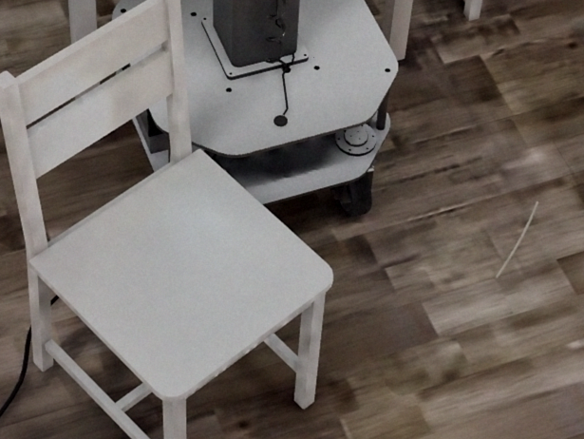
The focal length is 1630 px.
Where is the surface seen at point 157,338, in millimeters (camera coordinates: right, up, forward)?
(-233, -206, 2841)

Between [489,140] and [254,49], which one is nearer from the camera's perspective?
[254,49]

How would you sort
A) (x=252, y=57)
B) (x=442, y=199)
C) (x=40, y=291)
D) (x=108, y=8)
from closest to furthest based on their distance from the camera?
(x=40, y=291), (x=252, y=57), (x=442, y=199), (x=108, y=8)

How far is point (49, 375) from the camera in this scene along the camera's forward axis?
3.297 meters

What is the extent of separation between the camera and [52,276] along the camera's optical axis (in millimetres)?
2910

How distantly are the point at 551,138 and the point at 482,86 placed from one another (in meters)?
0.211

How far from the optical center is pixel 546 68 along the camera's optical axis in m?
3.857

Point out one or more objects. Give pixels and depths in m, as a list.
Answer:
- white chair (196, 308): 2.882 m

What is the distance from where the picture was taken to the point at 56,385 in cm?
328.4

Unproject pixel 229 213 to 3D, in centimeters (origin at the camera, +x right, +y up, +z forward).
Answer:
(-11.5, 1.1, 301.0)

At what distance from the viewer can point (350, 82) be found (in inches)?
128.44

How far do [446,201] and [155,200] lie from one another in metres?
0.832

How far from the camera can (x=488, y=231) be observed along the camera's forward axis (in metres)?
3.559

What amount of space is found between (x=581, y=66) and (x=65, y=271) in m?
1.516

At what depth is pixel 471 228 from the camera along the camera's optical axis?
3.562 meters

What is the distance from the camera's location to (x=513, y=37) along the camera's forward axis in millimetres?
3914

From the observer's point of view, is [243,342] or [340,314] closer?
[243,342]

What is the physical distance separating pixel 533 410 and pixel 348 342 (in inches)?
15.79
